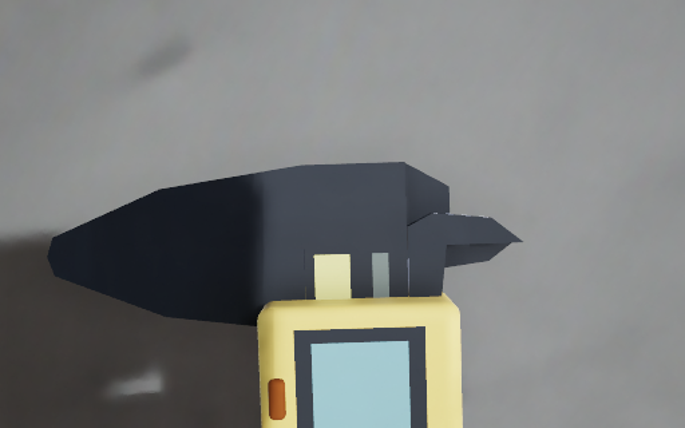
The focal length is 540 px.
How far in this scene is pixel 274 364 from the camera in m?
0.078

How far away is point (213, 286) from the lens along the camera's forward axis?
0.276 feet

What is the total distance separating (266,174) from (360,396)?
0.036 metres

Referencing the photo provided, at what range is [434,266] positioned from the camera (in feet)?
0.274

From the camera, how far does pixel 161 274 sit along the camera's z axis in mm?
84

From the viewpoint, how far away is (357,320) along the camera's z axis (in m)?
0.078

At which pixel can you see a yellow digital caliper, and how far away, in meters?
(171, 250), 0.084 meters

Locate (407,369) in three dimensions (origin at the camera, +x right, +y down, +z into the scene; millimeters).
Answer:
(9, 23, 78)

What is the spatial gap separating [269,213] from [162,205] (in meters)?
0.017

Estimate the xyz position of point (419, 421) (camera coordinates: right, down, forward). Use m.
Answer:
(0.011, 0.030, 0.078)

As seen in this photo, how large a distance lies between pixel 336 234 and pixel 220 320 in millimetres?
23

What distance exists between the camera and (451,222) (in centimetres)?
8.3

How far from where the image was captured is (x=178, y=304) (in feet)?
0.277

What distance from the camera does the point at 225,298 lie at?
84mm
